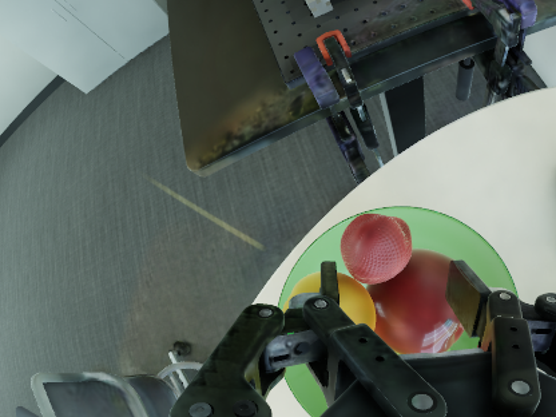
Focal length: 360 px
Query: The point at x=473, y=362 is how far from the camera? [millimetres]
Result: 84 mm
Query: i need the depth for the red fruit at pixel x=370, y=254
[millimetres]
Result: 192 mm
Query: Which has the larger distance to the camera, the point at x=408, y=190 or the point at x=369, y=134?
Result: the point at x=369, y=134
